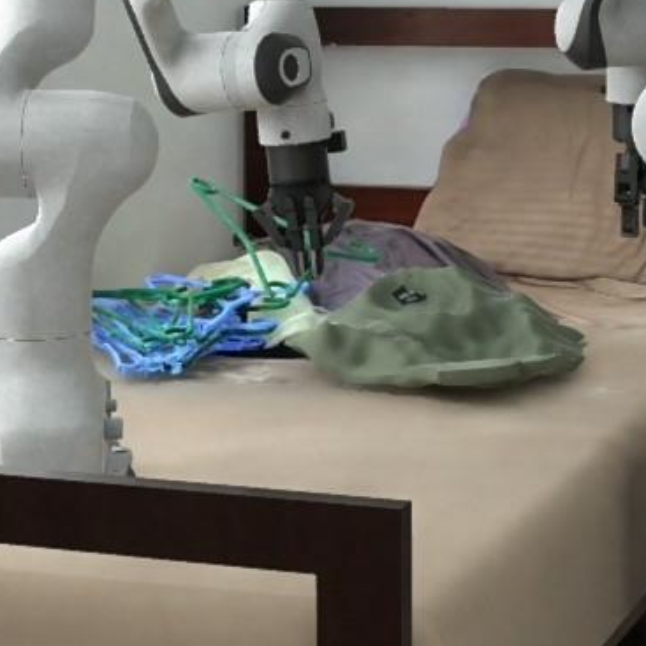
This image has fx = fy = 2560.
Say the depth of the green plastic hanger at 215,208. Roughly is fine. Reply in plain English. The green plastic hanger at 215,208 has a depth from the camera of 3.3 m.
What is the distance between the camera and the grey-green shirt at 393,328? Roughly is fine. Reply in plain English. The camera is separated from the grey-green shirt at 393,328 by 3.3 m.
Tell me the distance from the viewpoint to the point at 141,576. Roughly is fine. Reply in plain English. Measured from the camera, the point at 141,576 is 2.3 m away.
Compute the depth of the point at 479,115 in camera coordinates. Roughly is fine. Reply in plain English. The distance between the camera and the point at 479,115 comes out to 4.1 m.
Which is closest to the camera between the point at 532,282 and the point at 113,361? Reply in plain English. Of the two, the point at 532,282 and the point at 113,361, the one nearest the camera is the point at 113,361.
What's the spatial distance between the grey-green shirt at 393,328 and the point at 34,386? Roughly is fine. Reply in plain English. The distance separating the grey-green shirt at 393,328 and the point at 34,386 is roughly 0.8 m.
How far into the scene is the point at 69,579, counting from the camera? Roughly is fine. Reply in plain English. The z-distance from the camera to the point at 69,579 is 2.3 m.
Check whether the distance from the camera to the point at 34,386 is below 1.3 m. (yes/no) no
